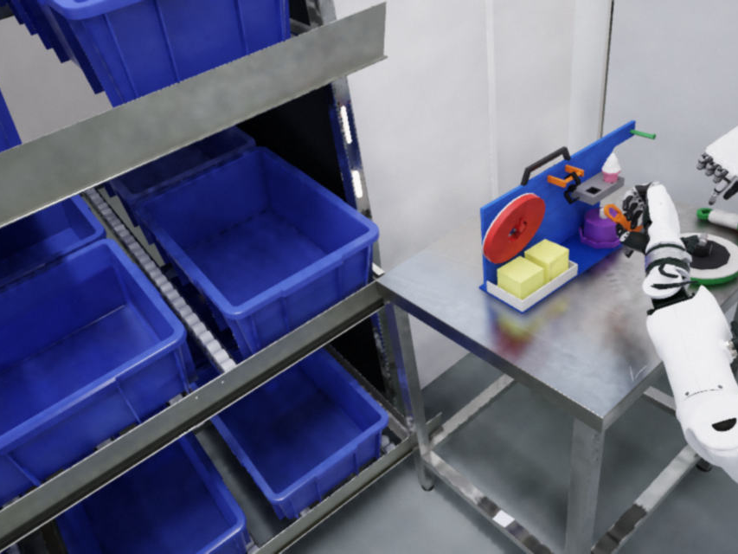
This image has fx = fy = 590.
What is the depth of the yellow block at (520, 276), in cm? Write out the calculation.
Physical span ≈ 7.1 cm
Opposite edges: (511, 294), (529, 261)
Span in pixels = √((529 - 511)² + (294 - 261)²) = 38 px
Depth = focal length · physical span / span in pixels = 590 · 7.1 / 38 = 110.2 cm
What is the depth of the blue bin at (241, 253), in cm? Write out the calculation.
Physical span ≈ 41.3 cm
Opposite edges: (183, 285), (333, 193)
Span in pixels = √((333 - 183)² + (285 - 193)²) = 176 px
Depth = focal length · physical span / span in pixels = 590 · 41.3 / 176 = 138.4 cm
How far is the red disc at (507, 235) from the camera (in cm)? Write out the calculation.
Physical span ≈ 13.7 cm
Opposite edges: (489, 260), (537, 196)
Span in pixels = √((537 - 489)² + (260 - 196)²) = 80 px
Depth = focal length · physical span / span in pixels = 590 · 13.7 / 80 = 101.0 cm
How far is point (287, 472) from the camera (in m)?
1.559
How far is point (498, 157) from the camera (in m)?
1.724
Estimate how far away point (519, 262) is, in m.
1.106
